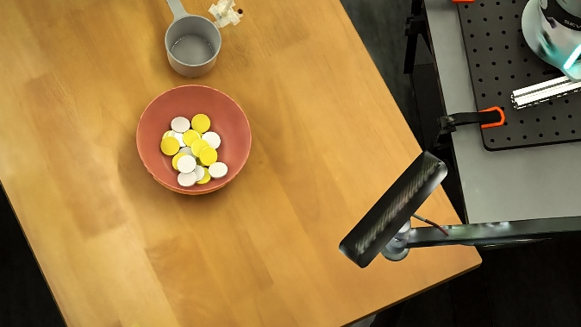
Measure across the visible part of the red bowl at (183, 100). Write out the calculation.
Physical span ≈ 16.7 cm
Opposite edges: (154, 99), (233, 178)
Span in pixels = √((233 - 154)² + (178 - 99)²) = 112 px
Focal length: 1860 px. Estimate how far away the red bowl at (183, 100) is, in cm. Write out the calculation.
Distance from the camera = focal length × physical span / span in pixels = 1860 × 16.7 / 112 = 277.3 cm
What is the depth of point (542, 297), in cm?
358.0
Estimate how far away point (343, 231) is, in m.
2.794
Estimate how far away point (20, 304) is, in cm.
347.7
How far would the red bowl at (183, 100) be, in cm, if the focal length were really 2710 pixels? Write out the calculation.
Distance from the camera = focal length × physical span / span in pixels = 2710 × 16.7 / 112 = 404.1 cm
